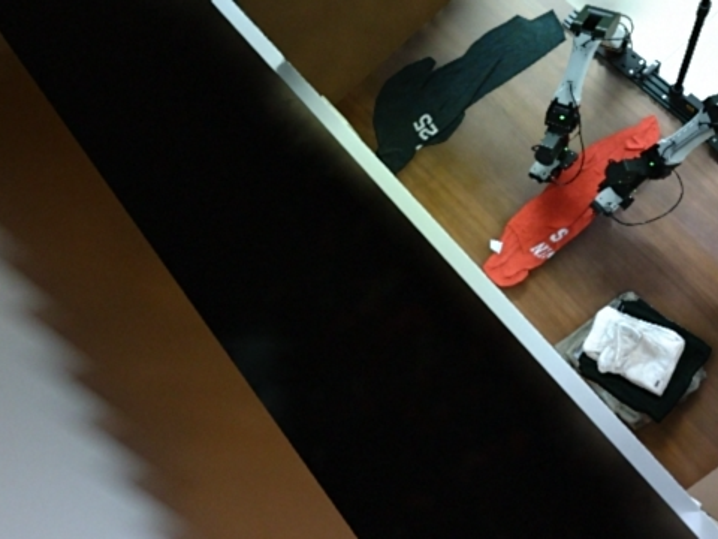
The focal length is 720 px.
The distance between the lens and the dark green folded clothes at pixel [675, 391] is 1.94 m.
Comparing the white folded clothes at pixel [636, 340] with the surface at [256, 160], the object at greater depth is the surface at [256, 160].
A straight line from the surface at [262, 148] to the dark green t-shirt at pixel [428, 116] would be 1.26 m long.
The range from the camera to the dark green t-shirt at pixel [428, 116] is 2.38 m.
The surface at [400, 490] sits 2.90 m from the camera.
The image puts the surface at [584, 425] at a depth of 2.74 m.
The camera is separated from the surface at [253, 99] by 3.51 m.
